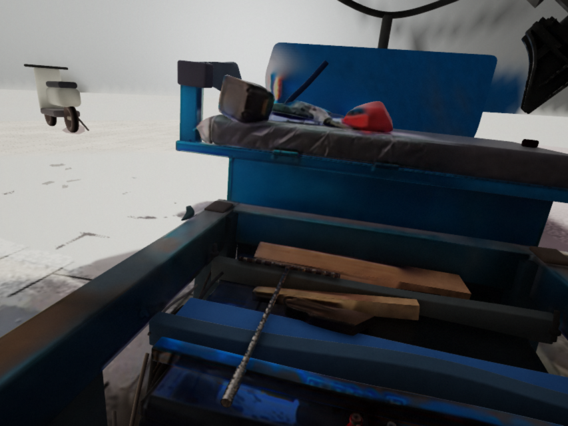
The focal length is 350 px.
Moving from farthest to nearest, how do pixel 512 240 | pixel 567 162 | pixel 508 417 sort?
pixel 512 240 > pixel 567 162 > pixel 508 417

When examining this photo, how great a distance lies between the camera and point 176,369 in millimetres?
405

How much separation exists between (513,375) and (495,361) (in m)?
0.045

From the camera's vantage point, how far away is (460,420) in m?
0.342

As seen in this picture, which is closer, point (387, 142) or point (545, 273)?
point (545, 273)

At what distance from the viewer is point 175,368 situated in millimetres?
405

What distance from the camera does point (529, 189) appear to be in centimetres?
66.1

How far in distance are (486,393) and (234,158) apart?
597 mm

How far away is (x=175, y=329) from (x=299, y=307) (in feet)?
0.547

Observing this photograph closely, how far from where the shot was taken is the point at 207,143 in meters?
0.788

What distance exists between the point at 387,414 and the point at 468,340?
0.209 metres

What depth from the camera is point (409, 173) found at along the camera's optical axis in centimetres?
69.8

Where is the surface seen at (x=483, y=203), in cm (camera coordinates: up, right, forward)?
(1.9, 39.3, 69.1)

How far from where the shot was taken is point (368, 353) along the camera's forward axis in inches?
15.60

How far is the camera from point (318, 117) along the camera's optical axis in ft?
2.701

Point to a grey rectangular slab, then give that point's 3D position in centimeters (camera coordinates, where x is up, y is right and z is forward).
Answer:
[234,134], at (16.7, -10.5, 74.4)

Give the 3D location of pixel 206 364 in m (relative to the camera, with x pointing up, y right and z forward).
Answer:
(-0.167, -0.086, 0.390)

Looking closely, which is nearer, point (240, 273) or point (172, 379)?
point (172, 379)
